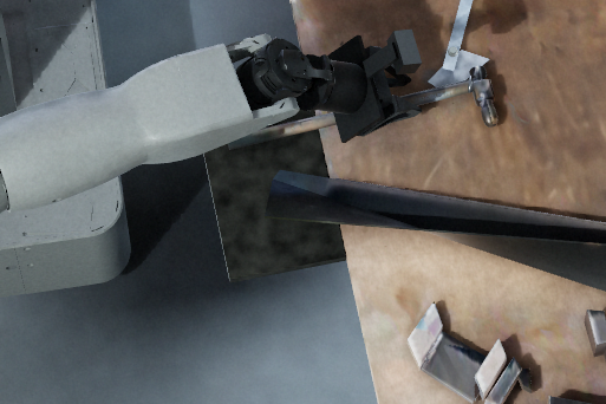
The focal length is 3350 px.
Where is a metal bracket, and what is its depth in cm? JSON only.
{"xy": [443, 364], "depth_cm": 367.9}
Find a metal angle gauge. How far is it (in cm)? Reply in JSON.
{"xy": [450, 75], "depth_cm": 381.9}
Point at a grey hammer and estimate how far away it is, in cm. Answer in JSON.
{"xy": [447, 91], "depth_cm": 379.4}
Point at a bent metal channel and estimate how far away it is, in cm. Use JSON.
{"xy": [490, 228], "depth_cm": 374.5}
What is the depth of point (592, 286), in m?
3.728
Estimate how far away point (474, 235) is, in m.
3.695
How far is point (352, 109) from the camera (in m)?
3.702
